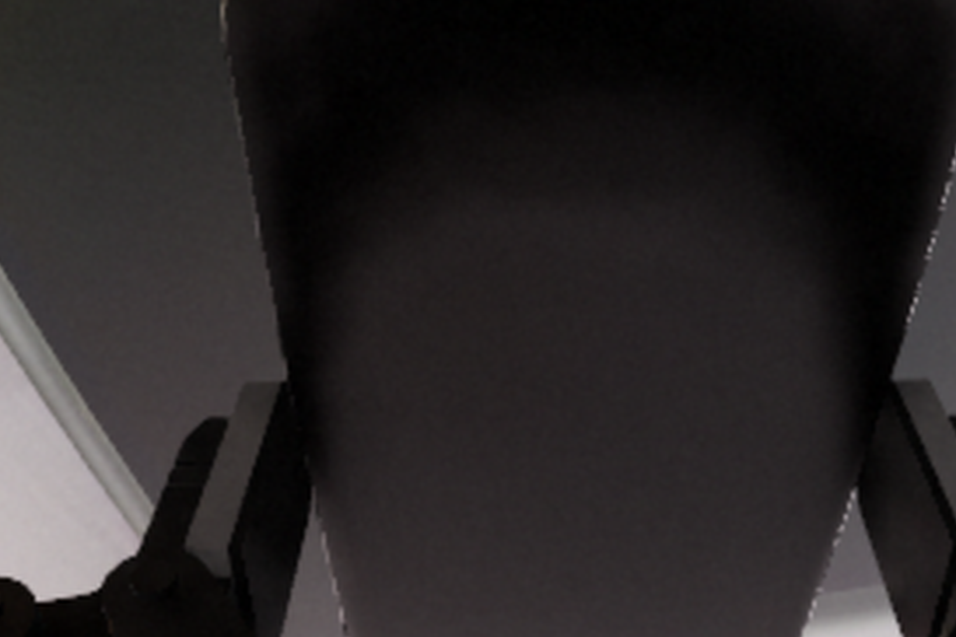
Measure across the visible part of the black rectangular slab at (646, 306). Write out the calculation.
True span ≈ 7.7 cm
Edges: (273, 306), (913, 306)
Apparent span = 913 − 273 = 640 px
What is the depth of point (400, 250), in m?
0.13
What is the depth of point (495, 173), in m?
0.12
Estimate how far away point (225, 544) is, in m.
0.12
